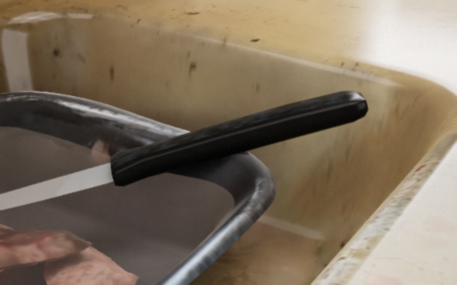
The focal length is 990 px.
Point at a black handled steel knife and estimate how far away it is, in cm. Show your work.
Pixel: (247, 137)
Edge pixels: (63, 184), (365, 100)
Span in the image = sqrt((365 - 63)^2 + (184 - 100)^2) = 313 px
Physical span: about 17.4 cm
Depth = focal length * physical span / span in the image = 990 * 17.4 / 313 = 55.0 cm
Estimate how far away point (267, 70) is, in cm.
60.8
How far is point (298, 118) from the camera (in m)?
0.543
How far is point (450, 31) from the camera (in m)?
0.629
